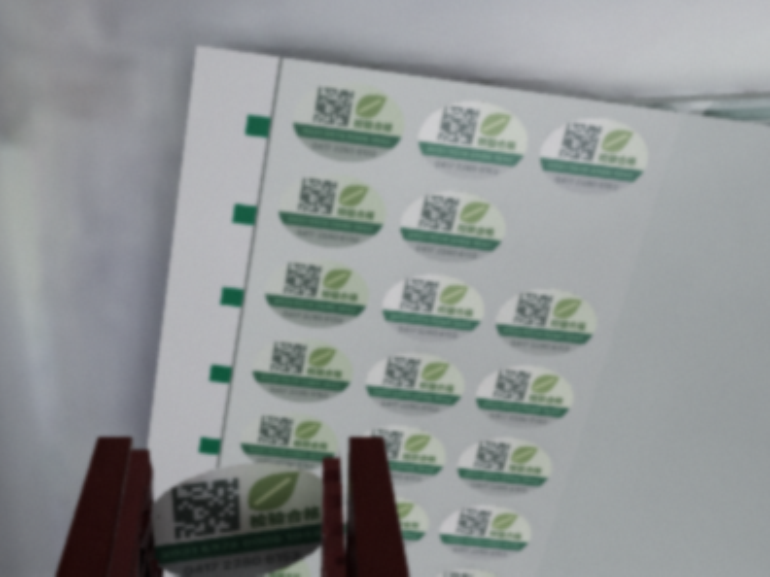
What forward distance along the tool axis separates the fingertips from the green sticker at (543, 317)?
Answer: 12.3 cm.
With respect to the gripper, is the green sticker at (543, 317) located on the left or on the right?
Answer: Right.
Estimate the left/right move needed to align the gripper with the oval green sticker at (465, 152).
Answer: Right: 4.2 cm.
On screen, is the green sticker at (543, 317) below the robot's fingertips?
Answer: No.
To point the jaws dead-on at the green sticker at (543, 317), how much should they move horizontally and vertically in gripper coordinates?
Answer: Right: 6.3 cm, down: 5.7 cm.
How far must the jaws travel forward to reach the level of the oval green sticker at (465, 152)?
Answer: 12.5 cm.
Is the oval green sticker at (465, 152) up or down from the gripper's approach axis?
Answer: Down.
